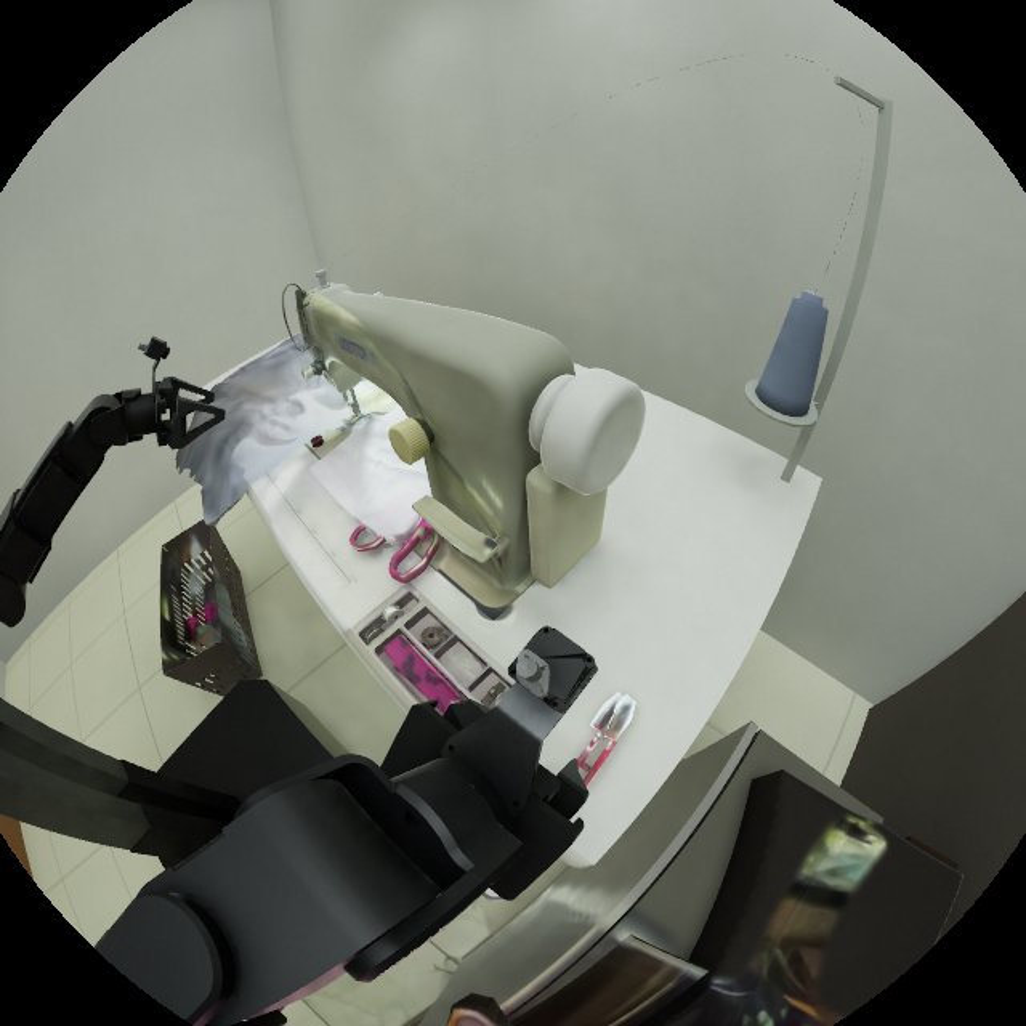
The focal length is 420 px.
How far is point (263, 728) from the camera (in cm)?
76.2
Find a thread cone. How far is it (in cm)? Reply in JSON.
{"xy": [795, 363], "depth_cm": 32.1}
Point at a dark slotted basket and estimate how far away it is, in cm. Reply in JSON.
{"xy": [233, 611], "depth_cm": 108.0}
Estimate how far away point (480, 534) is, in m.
0.352
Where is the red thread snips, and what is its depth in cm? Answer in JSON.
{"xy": [618, 702], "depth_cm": 31.0}
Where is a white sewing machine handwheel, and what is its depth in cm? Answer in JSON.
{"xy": [609, 419], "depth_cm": 24.1}
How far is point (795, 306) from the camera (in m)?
0.295
